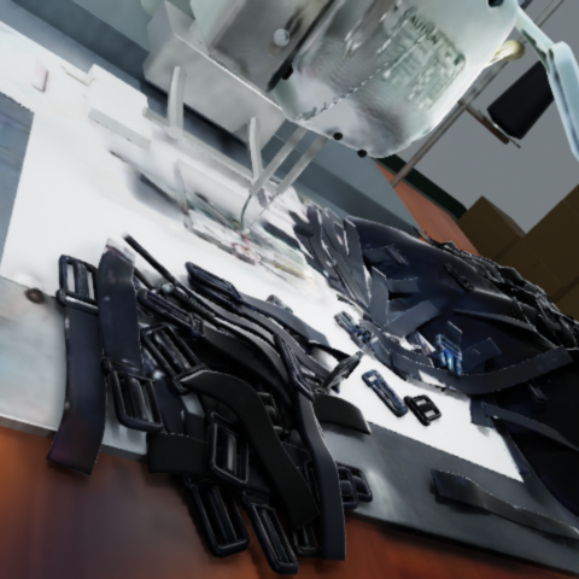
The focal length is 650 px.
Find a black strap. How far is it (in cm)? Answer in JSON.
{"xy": [322, 472], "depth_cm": 33.7}
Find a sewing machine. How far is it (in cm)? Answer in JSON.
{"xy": [292, 54], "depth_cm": 41.6}
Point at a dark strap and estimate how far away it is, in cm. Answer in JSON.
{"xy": [419, 372], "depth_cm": 56.8}
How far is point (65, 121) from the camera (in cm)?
48.9
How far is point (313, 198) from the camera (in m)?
0.79
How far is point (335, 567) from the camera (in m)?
0.33
